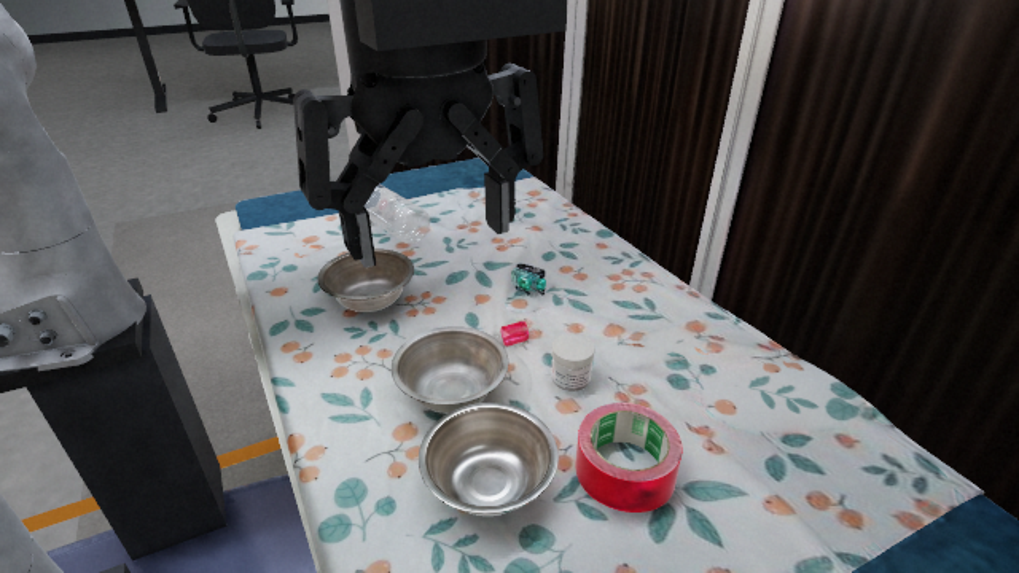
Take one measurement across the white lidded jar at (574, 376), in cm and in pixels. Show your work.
True span ≈ 4.8 cm
Edges: (551, 374), (590, 378)
Span in pixels = sqrt((590 - 551)^2 + (378 - 374)^2) = 39 px
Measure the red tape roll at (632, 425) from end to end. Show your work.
True span ≈ 11.0 cm
Edges: (616, 509), (637, 404)
Span in pixels = sqrt((637 - 616)^2 + (509 - 404)^2) = 107 px
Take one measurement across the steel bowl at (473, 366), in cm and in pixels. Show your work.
True span ≈ 13.4 cm
Edges: (396, 386), (504, 348)
Span in pixels = sqrt((504 - 396)^2 + (386 - 348)^2) = 114 px
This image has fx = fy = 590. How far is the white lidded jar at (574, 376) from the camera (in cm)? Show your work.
Depth = focal length * true span / span in pixels = 590 * 4.8 / 39 = 72.6 cm
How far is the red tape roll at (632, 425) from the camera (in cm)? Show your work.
Depth = focal length * true span / span in pixels = 590 * 11.0 / 107 = 60.7 cm
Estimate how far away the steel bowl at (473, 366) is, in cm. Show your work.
Depth = focal length * true span / span in pixels = 590 * 13.4 / 114 = 69.4 cm
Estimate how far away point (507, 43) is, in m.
1.343
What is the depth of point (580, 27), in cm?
120.4
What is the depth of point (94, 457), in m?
0.819
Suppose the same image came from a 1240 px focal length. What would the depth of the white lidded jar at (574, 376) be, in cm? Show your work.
Depth = focal length * true span / span in pixels = 1240 * 4.8 / 39 = 152.6 cm
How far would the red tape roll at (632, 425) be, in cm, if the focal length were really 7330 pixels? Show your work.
Depth = focal length * true span / span in pixels = 7330 * 11.0 / 107 = 753.6 cm
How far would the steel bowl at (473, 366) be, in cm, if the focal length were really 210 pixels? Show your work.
Depth = focal length * true span / span in pixels = 210 * 13.4 / 114 = 24.7 cm
